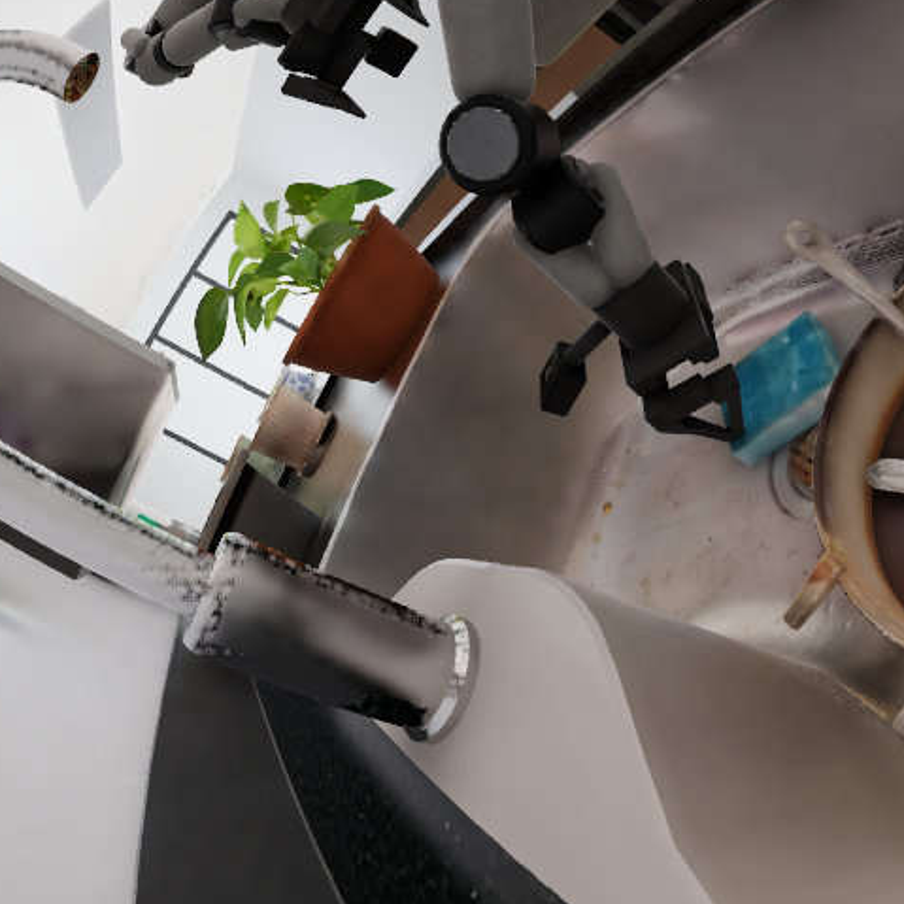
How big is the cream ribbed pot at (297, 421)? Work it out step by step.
Actual size ≈ 8.9 cm
Edges: (280, 462), (311, 404)
Apparent size = √((311 − 280)² + (462 − 404)²) = 66 px
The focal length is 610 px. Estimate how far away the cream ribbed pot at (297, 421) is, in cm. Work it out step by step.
Depth = focal length × actual size / apparent size = 610 × 8.9 / 66 = 82.3 cm
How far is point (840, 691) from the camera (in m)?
0.237
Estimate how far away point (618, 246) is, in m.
0.362
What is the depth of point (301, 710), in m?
0.378
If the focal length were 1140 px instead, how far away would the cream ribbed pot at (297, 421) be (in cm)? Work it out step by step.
Depth = focal length × actual size / apparent size = 1140 × 8.9 / 66 = 153.7 cm
